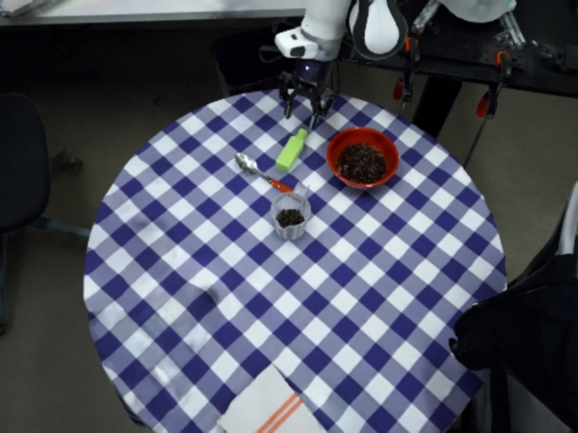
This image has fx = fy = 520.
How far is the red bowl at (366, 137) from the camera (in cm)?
118.6
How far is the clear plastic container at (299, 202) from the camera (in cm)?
111.7
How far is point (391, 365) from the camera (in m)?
1.03
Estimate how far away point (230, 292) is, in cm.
109.0
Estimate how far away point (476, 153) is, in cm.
218.7
